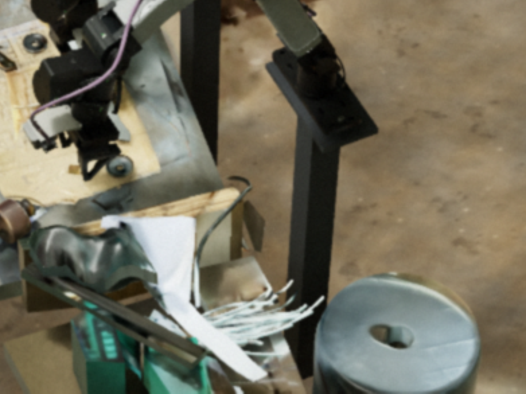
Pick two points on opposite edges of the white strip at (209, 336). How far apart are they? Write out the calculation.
Physical size ~ 19.9 cm
Opposite edges: (161, 294), (258, 379)
Apparent size = sqrt((258 - 161)**2 + (379 - 294)**2) = 129 px
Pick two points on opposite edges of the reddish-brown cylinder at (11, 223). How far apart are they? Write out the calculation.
Physical size ~ 7.0 cm
Opposite edges: (10, 243), (13, 199)
Apparent size = sqrt((13 - 10)**2 + (243 - 199)**2) = 44 px
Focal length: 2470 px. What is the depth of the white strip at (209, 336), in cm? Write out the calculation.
Distance from the camera = focal length * physical size / apparent size = 2470 * 19.9 / 129 = 381.0 cm
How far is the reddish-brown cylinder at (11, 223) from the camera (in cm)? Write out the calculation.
Distance from the camera = focal length * physical size / apparent size = 2470 * 7.0 / 44 = 393.0 cm
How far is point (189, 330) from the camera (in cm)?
375.4
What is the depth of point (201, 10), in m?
4.503
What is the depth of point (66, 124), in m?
3.800
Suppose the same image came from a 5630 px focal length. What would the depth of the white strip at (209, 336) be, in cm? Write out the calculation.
Distance from the camera = focal length * physical size / apparent size = 5630 * 19.9 / 129 = 868.5 cm
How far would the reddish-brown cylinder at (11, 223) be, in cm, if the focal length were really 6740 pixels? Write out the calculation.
Distance from the camera = focal length * physical size / apparent size = 6740 * 7.0 / 44 = 1072.3 cm
